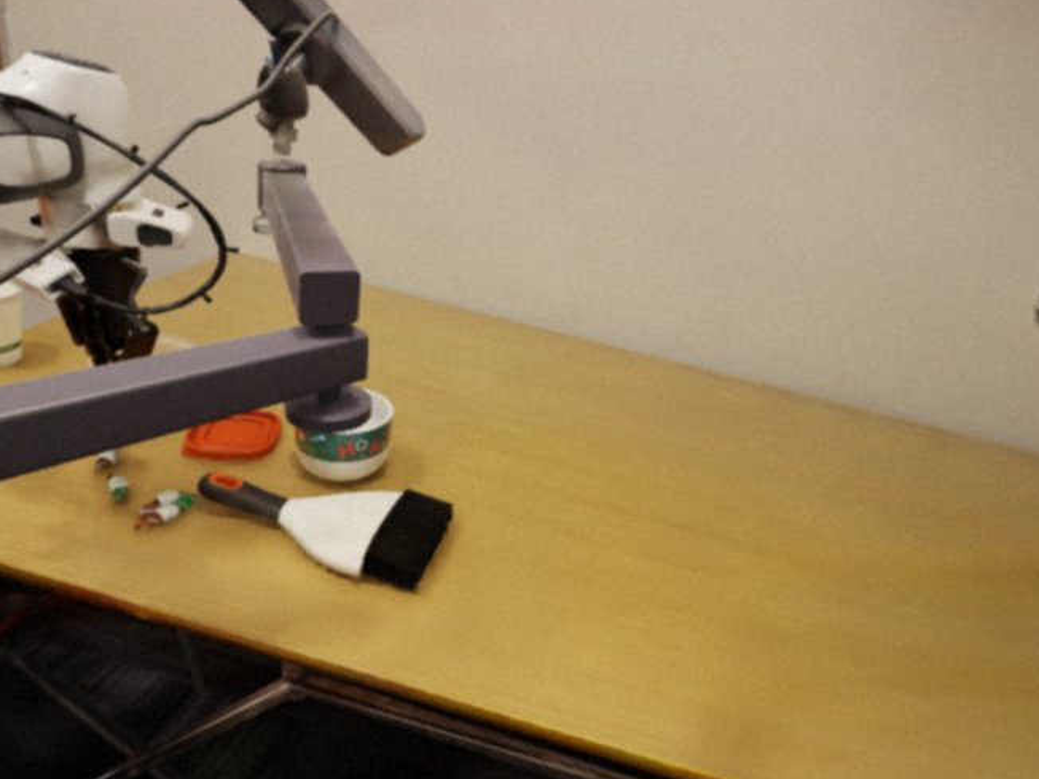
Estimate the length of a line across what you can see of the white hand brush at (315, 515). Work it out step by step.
Physical size ≈ 28.6 cm
Edges: (197, 484), (436, 547)
Size in the image = √((436 − 197)² + (547 − 484)²) = 247 px
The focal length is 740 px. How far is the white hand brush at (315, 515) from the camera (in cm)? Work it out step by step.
Distance from the camera = focal length × physical size ÷ size in the image = 740 × 28.6 ÷ 247 = 85.7 cm
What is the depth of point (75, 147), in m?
0.687
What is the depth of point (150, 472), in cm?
91.5
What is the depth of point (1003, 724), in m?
0.813
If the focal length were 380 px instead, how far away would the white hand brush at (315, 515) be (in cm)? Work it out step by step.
Distance from the camera = focal length × physical size ÷ size in the image = 380 × 28.6 ÷ 247 = 44.0 cm
